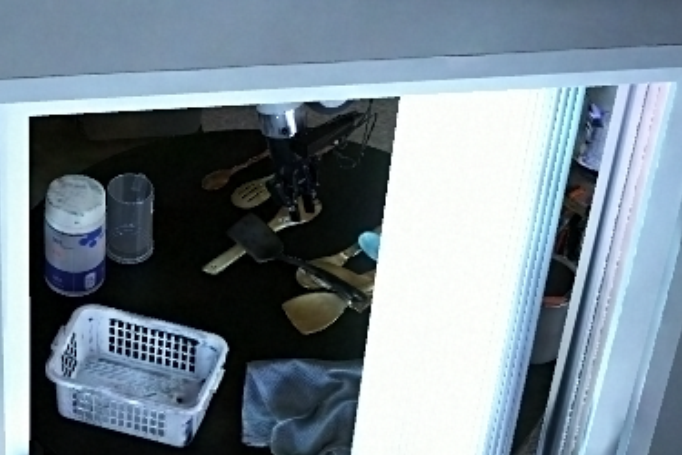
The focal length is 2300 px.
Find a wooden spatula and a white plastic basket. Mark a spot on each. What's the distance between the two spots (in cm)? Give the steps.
Wooden spatula: pixel (308, 308), depth ~ 426.4 cm
White plastic basket: pixel (175, 419), depth ~ 394.9 cm
Offset in the image plane ~ 29.5 cm
Depth offset = 426.4 - 394.9 = 31.5 cm
Distance = sqrt(offset in the image plane**2 + depth offset**2) = sqrt(29.5**2 + 31.5**2) = 43.2 cm
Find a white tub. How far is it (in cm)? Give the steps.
Position in the image: (71, 204)
Edges: (75, 174), (75, 296)
Span in the image = 296 - 174 = 122 px
Actual span ~ 23.1 cm
Depth = focal length * actual span / span in the image = 2300 * 23.1 / 122 = 435.5 cm
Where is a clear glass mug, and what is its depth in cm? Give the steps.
Position in the image: (122, 213)
Edges: (129, 173), (129, 263)
Span in the image = 263 - 173 = 90 px
Actual span ~ 17.0 cm
Depth = focal length * actual span / span in the image = 2300 * 17.0 / 90 = 434.4 cm
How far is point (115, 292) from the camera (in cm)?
426.0
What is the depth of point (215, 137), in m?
4.60
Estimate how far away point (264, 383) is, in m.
4.11
